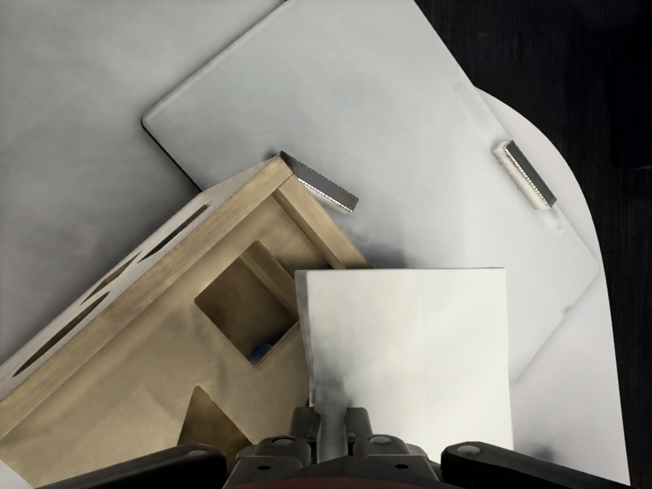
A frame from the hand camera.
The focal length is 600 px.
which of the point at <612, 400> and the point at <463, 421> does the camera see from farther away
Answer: point at <612, 400>
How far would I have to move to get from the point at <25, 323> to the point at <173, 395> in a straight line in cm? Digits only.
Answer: 14.4
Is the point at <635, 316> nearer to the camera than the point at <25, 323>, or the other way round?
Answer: point at <25, 323>
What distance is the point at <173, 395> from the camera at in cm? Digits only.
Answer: 21.8
